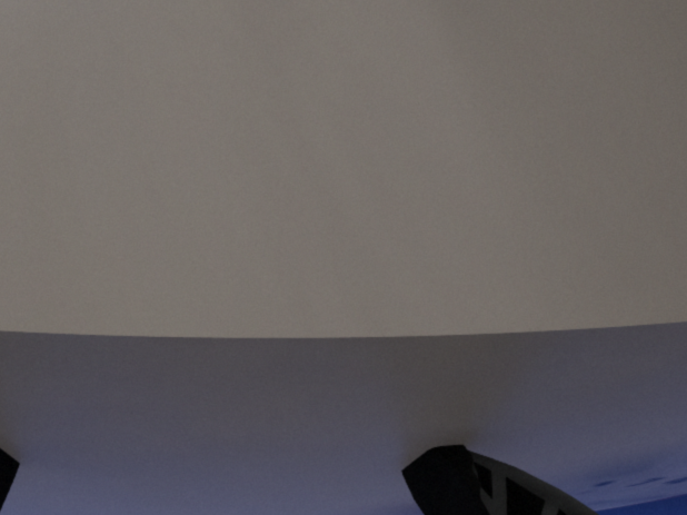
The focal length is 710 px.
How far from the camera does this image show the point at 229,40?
10.5cm

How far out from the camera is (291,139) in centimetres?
9.6

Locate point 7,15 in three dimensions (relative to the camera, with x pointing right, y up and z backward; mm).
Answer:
(-55, 40, -103)

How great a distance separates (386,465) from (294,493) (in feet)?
0.10

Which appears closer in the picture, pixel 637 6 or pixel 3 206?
pixel 3 206

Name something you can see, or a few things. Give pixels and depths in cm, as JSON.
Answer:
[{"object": "white box", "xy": [417, 77], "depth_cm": 10.6}]

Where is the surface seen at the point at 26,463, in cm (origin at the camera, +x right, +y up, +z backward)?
(-6.5, -4.5, -13.4)

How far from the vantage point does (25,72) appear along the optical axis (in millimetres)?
97

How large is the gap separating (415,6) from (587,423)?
8.3cm

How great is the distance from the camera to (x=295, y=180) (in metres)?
0.09

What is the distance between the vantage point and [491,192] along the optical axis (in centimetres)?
9.6

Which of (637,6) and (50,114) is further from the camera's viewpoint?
(637,6)

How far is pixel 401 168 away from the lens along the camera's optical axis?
0.10 meters

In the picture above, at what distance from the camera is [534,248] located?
0.09 meters

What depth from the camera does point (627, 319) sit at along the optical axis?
8.9 centimetres

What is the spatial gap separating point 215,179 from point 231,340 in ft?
0.07

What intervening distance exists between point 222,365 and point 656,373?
0.07m
